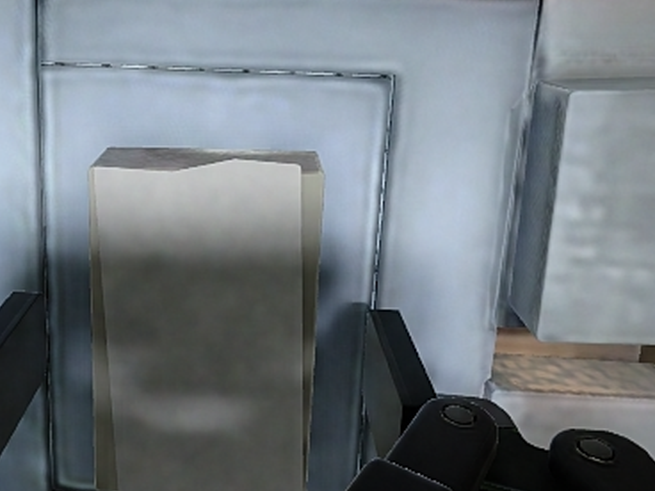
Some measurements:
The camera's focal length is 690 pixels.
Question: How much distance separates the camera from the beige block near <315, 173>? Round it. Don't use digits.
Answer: fourteen centimetres

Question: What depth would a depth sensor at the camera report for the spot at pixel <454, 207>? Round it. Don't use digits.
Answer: seventeen centimetres

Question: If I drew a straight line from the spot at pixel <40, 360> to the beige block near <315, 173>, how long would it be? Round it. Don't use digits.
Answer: seven centimetres

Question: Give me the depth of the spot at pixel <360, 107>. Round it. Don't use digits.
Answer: sixteen centimetres

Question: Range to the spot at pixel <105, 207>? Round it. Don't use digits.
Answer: fourteen centimetres

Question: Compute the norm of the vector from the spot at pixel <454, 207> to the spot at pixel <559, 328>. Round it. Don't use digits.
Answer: three centimetres

